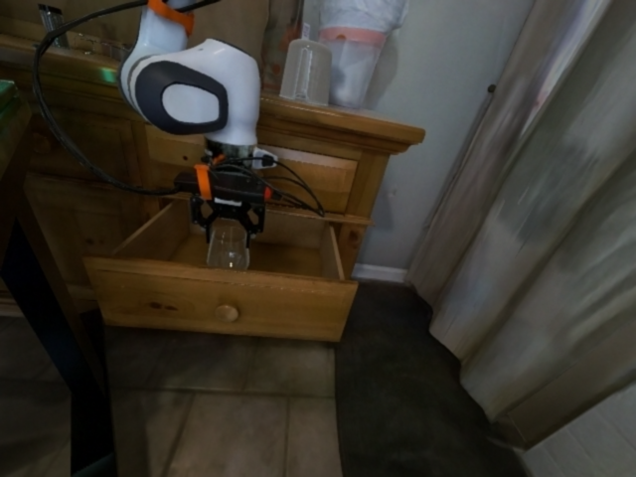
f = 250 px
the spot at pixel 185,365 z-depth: 0.876 m.
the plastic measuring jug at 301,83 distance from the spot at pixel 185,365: 0.960 m.
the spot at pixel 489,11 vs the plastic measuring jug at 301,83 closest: The plastic measuring jug at 301,83.
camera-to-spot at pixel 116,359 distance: 0.852 m.
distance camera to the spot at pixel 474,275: 0.942 m.
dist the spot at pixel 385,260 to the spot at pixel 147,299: 1.180 m.
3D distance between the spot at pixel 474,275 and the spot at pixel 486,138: 0.569 m.
